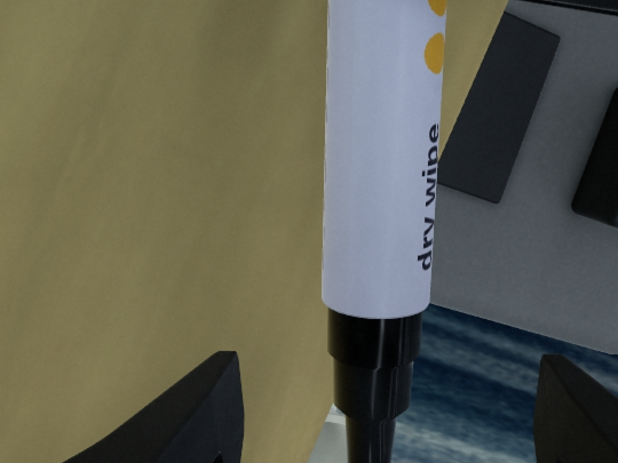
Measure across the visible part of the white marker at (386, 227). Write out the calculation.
Real span: about 1.6 cm
Edges: (322, 226), (433, 229)
Span in the image = sqrt((433 - 322)^2 + (229 - 226)^2) = 111 px
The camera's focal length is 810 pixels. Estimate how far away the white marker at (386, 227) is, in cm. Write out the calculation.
Distance from the camera = focal length * real span / span in the image = 810 * 1.6 / 111 = 11.7 cm
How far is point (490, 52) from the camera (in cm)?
87.4
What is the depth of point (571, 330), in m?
1.00
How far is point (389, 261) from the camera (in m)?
0.12
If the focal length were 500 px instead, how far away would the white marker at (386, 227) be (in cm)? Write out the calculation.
Distance from the camera = focal length * real span / span in the image = 500 * 1.6 / 111 = 7.2 cm
